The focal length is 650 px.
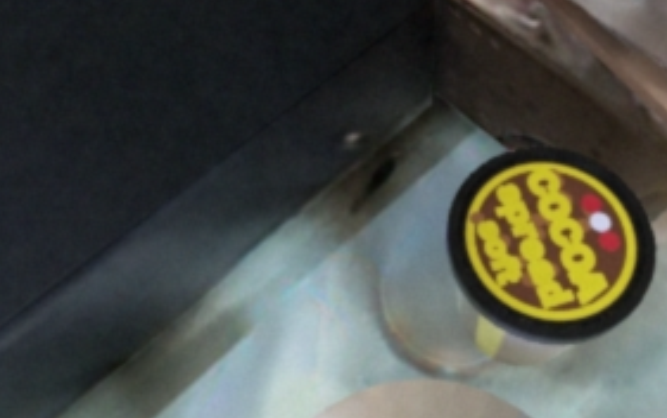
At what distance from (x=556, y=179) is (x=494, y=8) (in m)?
0.100

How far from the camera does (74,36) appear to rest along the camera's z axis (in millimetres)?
371

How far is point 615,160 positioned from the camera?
343mm

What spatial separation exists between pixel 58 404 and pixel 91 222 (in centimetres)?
12.3

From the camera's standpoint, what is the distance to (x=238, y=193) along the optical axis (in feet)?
1.181

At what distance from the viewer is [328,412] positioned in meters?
0.139

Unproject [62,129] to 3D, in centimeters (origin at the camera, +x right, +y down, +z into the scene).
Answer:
(-13.3, -4.2, 34.4)

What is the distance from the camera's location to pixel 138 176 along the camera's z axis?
327 mm

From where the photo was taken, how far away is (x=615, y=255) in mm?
288

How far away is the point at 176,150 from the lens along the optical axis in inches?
13.05

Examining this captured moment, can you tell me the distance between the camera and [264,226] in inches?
16.06

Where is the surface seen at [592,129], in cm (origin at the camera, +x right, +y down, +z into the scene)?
(14.4, -4.4, 33.9)

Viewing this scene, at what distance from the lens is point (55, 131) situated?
1.128 feet

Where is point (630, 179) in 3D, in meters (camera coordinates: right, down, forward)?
(0.168, -0.017, 0.345)
